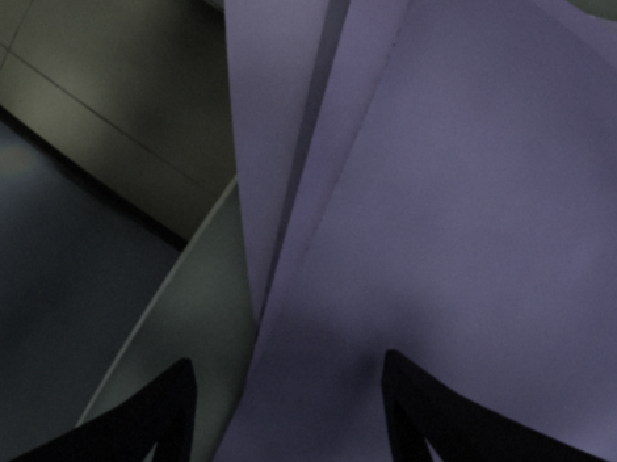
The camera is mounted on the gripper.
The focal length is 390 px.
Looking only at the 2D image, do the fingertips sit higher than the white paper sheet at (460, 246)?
No.
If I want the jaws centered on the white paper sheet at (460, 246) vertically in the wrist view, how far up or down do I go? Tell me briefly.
About 0.036 meters up.
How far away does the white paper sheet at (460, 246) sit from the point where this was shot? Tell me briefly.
Maybe 0.102 meters.
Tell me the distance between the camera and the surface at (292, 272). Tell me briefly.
Somewhere near 0.104 meters.
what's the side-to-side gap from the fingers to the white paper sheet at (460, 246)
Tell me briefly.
Maybe 0.048 meters to the right.
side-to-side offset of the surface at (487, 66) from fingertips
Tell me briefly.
0.050 meters to the right, more or less.
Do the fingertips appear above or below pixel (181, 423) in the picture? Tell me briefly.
In the picture, the fingertips are above pixel (181, 423).
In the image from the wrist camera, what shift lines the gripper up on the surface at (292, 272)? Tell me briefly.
Roughly 0.002 meters to the right and 0.029 meters up.
